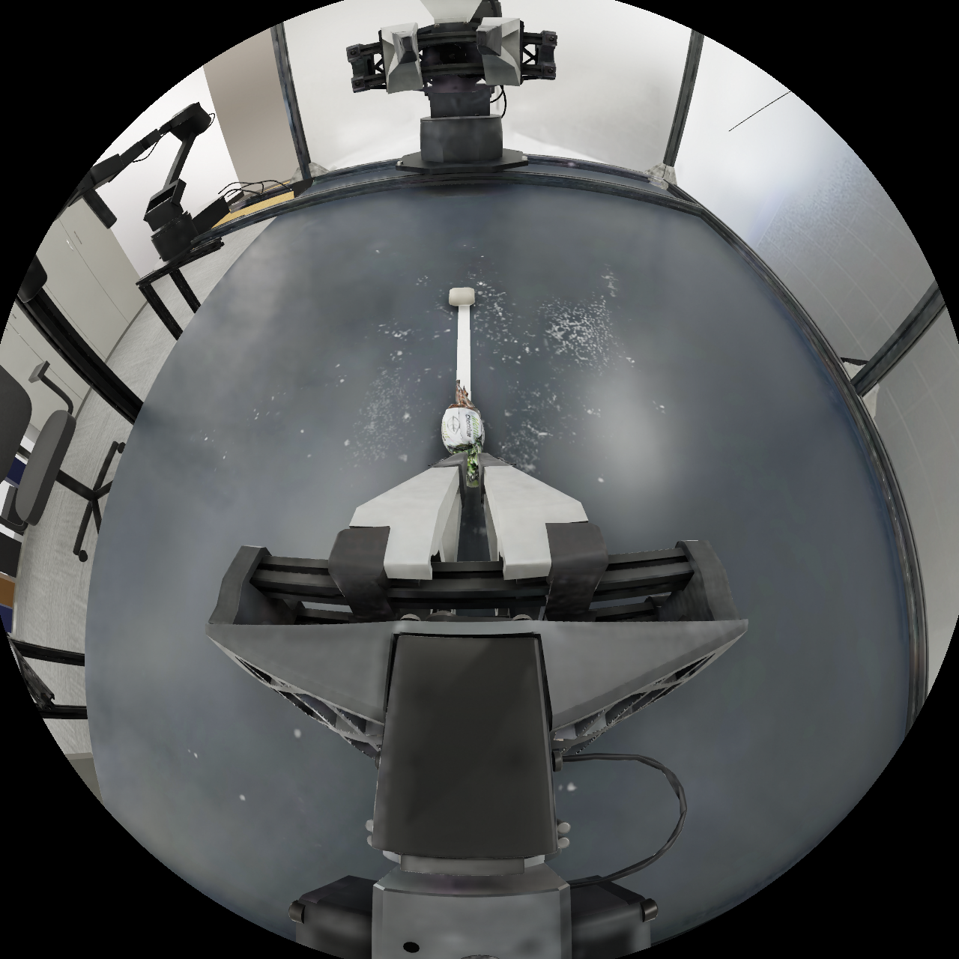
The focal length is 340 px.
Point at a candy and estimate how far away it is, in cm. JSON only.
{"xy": [463, 419], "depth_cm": 17.0}
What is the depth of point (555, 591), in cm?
8.3
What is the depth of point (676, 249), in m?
0.31
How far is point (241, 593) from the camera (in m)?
0.08
